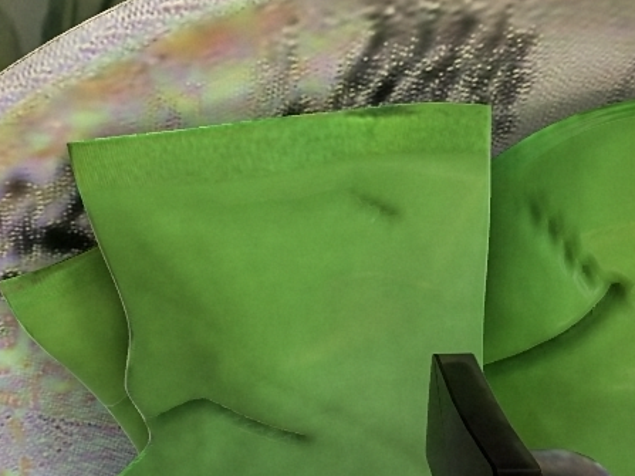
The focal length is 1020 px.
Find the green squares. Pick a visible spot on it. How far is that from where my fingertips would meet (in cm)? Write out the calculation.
Where the fingertips would meet: at (188, 370), depth ≈ 19.2 cm
Green squares: at (279, 274), depth ≈ 21.0 cm
Ahead = object depth − fingertip depth = 21.0 − 19.2 = 1.8 cm
Right of the fingertips ≈ 1.8 cm
Down from the fingertips ≈ -1.6 cm
Distance = √(ahead² + right² + down²) = √(1.8² + 1.8² + (-1.6)²) = 3.0 cm
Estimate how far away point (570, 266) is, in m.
0.22
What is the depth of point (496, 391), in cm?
22.8
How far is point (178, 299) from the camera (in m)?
0.21
